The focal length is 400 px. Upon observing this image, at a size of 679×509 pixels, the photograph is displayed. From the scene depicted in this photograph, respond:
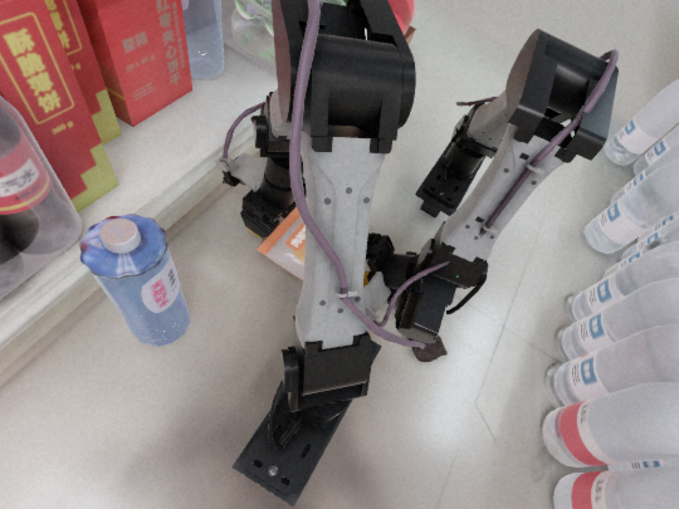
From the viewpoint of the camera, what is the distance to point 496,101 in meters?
0.535

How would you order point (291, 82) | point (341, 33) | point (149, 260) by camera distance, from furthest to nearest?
point (149, 260) → point (341, 33) → point (291, 82)

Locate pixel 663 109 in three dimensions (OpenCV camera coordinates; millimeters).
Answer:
(854, -381, 935)

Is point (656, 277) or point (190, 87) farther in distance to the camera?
point (190, 87)

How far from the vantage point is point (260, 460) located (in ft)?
1.499

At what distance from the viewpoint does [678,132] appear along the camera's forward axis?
0.960 meters

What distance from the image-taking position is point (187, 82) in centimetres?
71.2

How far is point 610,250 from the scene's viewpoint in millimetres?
880

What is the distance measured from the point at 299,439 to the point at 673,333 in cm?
51.8

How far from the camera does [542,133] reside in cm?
36.2

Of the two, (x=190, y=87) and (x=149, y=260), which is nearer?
(x=149, y=260)

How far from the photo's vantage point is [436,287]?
1.801 feet

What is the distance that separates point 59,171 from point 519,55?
1.787 feet

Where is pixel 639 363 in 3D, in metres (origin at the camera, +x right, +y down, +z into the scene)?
(0.437, 0.159, 0.529)

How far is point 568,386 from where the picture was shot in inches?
26.09

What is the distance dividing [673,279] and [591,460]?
306 millimetres

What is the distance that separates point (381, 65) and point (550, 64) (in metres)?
0.194

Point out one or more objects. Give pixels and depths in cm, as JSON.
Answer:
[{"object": "blue water bottle", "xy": [159, 308], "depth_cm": 52.3}]
